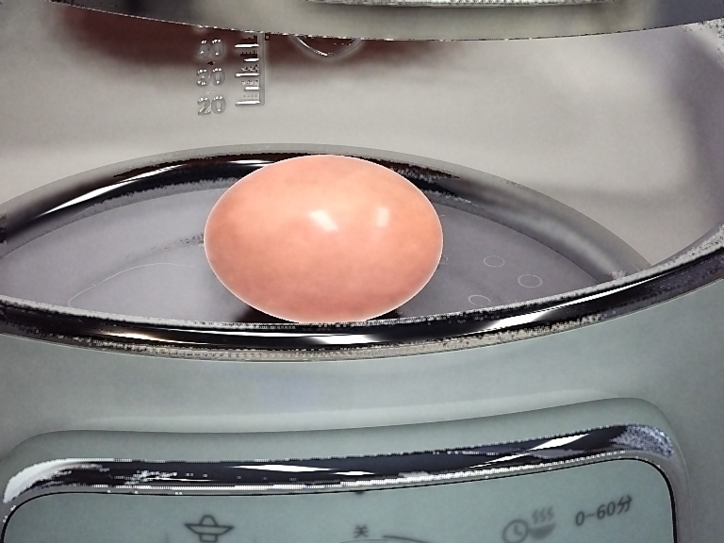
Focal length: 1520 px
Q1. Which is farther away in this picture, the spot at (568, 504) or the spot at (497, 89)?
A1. The spot at (497, 89)

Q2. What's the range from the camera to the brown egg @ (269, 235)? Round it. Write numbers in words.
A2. Thirty-five centimetres

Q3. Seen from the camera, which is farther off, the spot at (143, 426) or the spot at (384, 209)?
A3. The spot at (384, 209)

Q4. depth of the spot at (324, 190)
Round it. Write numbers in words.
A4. Thirty-six centimetres

